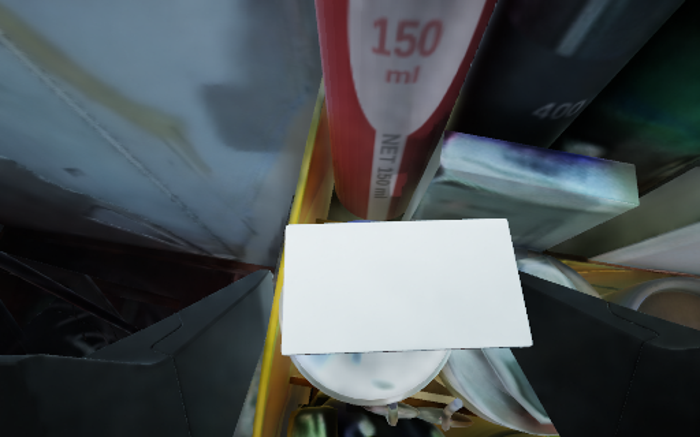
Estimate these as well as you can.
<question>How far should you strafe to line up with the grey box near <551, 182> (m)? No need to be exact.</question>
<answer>0.07 meters to the right</answer>
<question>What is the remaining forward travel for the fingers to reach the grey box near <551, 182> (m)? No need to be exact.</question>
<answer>0.03 meters</answer>
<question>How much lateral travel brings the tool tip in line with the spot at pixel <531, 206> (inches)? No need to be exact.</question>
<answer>3 inches to the right</answer>
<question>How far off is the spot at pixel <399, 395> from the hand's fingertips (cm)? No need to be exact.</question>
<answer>6 centimeters</answer>
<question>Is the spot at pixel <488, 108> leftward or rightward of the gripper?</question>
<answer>right</answer>
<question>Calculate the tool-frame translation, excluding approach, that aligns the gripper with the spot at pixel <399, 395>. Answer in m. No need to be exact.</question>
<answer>0.01 meters to the right; 0.06 meters down</answer>
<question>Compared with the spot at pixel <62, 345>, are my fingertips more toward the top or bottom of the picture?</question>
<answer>top</answer>
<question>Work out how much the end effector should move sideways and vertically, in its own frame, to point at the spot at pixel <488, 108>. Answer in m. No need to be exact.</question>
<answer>0.05 meters to the right; 0.05 meters up</answer>
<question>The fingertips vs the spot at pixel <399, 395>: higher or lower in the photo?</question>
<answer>higher</answer>
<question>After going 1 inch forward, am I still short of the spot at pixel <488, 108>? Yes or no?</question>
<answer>yes</answer>
